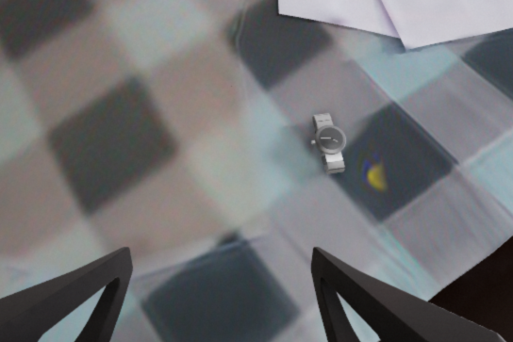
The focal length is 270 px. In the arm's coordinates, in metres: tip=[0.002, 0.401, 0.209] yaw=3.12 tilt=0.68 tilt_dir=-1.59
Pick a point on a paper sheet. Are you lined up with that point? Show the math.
Paper sheet: at (455, 4)
Where the gripper would land if it went straight down: (228, 258)
Error right in the picture ≈ 0.290 m
Error up in the picture ≈ 0.313 m
Picture right, in the arm's axes = (cos(yaw), sin(yaw)) = (cos(3.12), sin(3.12)) = (-1.000, 0.022)
Picture up, in the arm's axes = (-sin(yaw), cos(yaw)) = (-0.022, -1.000)
Move = error right * picture right + error up * picture up = 0.290 * (-1.000, 0.022) + 0.313 * (-0.022, -1.000) = (-0.297, -0.307) m
New position = tip + move = (0.002, 0.401) + (-0.297, -0.307) = (-0.295, 0.094) m
Distance to move = sqrt((-0.297)^2 + (-0.307)^2) = 0.427 m
Lined up (within 0.02 m)? 0.427 >= 0.02, so no
